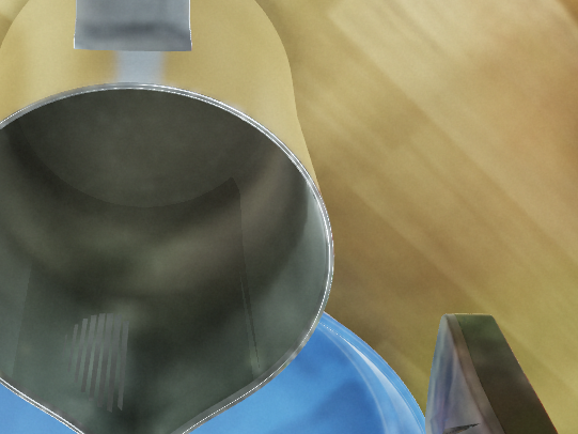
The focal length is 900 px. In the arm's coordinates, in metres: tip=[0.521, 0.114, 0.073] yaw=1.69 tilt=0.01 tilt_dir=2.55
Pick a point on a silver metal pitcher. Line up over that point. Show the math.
Silver metal pitcher: pixel (126, 154)
Going straight down, the gripper lands at: (148, 87)
Gap right in the picture ≈ -0.006 m
Gap up in the picture ≈ -0.018 m
Picture right, in the arm's axes = (cos(yaw), sin(yaw)) = (cos(1.69), sin(1.69)) = (-0.119, 0.993)
Picture up, in the arm's axes = (-sin(yaw), cos(yaw)) = (-0.993, -0.119)
Move = gap right × picture right + gap up × picture up = -0.006 × (-0.119, 0.993) + (-0.018) × (-0.993, -0.119) = (0.019, -0.004) m
New position = tip + move = (0.521, 0.114) + (0.019, -0.004) = (0.540, 0.110) m
Distance to move = √(0.019² + (-0.004)²) = 0.019 m
Lined up to begin with (within 0.02 m)? 0.019 < 0.02, so yes
